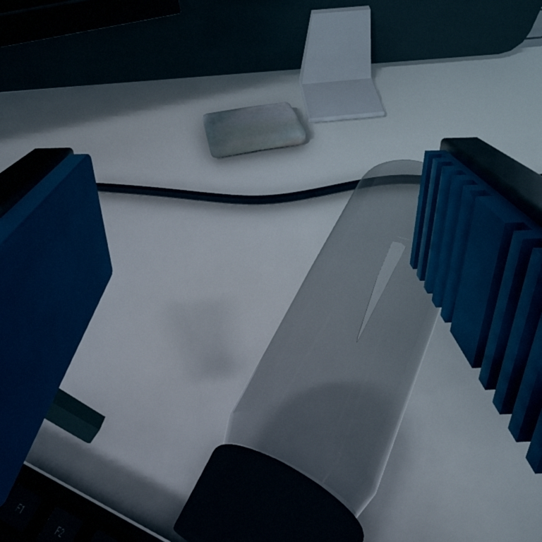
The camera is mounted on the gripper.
How much approach distance remains between the fingertips and the grey rounded slab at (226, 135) in centimetres? Use a full sentence.
=> To be level with the grey rounded slab, the gripper must still advance 25.7 centimeters.
Where is the long black cable left-right relative to the gripper fingers, and how far in centimetres? Use a full sentence.
=> I need to move sideways to line up with the long black cable, and the move is 0.5 centimeters right.
pointing at the surface at (243, 13): required horizontal and vertical move
In centimetres, please. Use a full sentence.
=> You point straight at the surface at (243, 13) after moving 0.4 centimeters left and 1.9 centimeters up.
